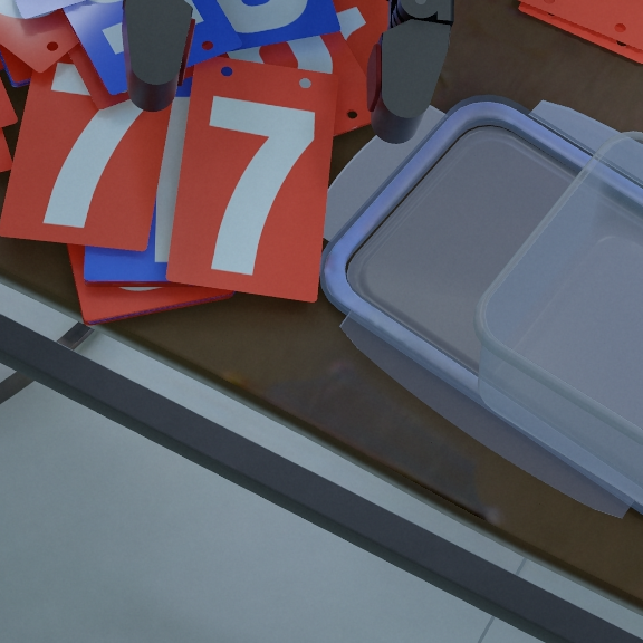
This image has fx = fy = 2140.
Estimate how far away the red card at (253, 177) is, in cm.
112.0
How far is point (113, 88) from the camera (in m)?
1.14
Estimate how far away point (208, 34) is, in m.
1.16
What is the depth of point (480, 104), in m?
1.16
